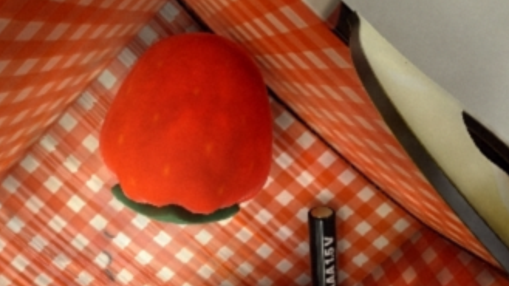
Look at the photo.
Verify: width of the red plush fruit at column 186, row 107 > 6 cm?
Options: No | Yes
No
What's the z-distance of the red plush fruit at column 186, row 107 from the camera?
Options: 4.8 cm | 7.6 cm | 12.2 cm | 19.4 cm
12.2 cm
